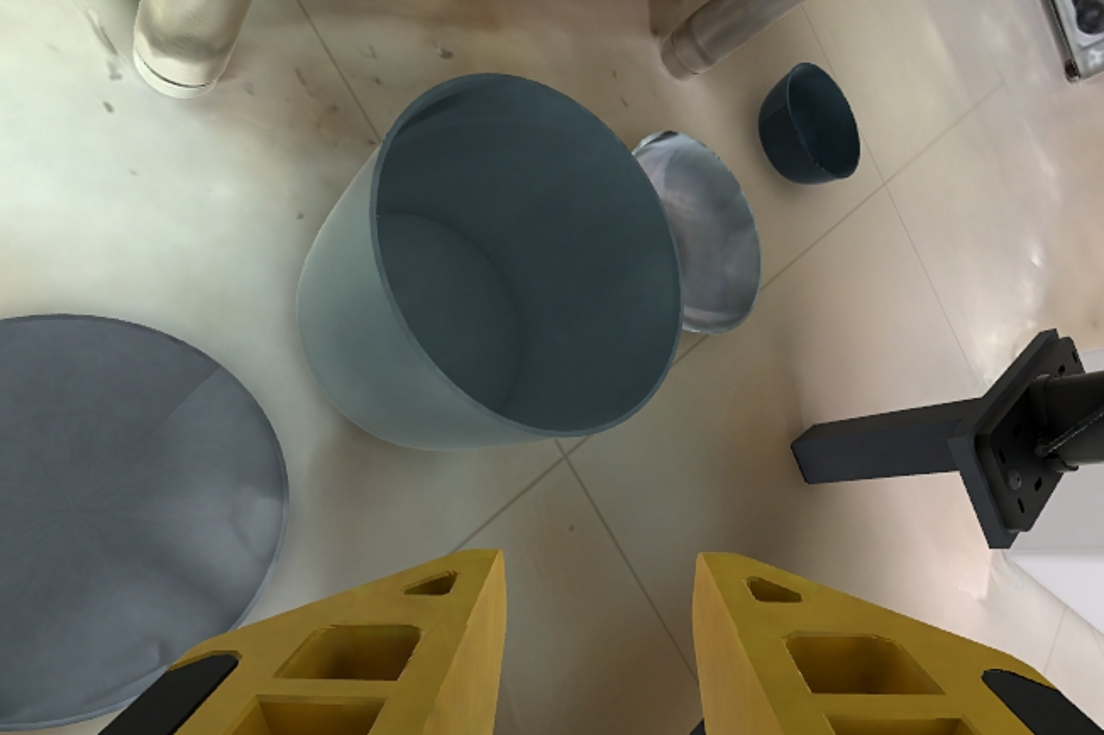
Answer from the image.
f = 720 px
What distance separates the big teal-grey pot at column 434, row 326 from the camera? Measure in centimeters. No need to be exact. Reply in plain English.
I'd estimate 46 centimetres.
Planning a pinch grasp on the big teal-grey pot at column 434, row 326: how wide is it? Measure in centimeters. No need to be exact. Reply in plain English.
Somewhere near 18 centimetres.
